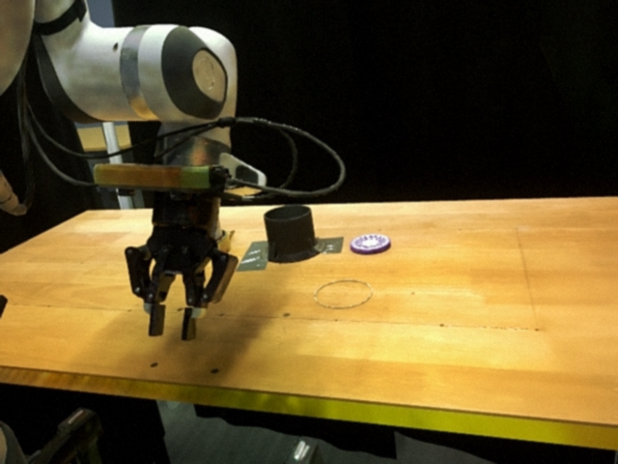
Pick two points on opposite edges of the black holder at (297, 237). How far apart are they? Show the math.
Real size ≈ 7.9 cm
Edges: (266, 237), (314, 230)
Size in the image = √((314 − 266)² + (237 − 230)²) = 49 px
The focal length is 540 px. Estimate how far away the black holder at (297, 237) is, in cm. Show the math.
Depth = focal length × real size ÷ size in the image = 540 × 7.9 ÷ 49 = 87.1 cm
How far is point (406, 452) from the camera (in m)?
1.591
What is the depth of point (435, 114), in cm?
123.5
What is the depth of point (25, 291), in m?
0.879
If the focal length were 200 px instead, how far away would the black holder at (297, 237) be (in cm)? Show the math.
Depth = focal length × real size ÷ size in the image = 200 × 7.9 ÷ 49 = 32.2 cm
